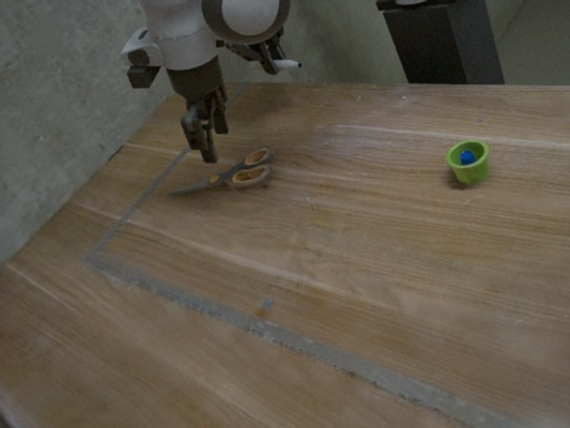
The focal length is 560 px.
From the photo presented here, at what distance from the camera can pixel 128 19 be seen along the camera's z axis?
121.2cm

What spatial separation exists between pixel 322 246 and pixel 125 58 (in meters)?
0.369

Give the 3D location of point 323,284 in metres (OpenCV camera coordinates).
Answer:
(0.048, 0.087, 0.697)

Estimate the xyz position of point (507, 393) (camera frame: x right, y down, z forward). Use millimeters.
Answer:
(201, 162, 506)

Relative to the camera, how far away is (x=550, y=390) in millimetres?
491

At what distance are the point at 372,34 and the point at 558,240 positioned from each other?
4.414 feet

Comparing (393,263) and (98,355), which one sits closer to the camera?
(393,263)

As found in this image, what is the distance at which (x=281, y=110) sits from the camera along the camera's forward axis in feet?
3.405

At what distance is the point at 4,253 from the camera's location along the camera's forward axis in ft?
3.629

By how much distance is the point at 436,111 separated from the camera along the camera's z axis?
0.831 metres

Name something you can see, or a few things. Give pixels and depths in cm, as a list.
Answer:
- green cup (480,170): 68.3 cm

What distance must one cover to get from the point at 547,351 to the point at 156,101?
3.328ft

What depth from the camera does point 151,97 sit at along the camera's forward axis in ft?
4.191

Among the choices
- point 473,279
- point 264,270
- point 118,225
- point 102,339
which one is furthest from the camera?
point 118,225

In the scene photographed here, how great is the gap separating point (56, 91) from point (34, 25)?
12.7cm

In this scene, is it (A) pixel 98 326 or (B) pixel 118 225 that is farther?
(B) pixel 118 225

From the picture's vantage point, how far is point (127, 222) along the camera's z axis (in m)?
1.011

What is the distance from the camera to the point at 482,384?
521 millimetres
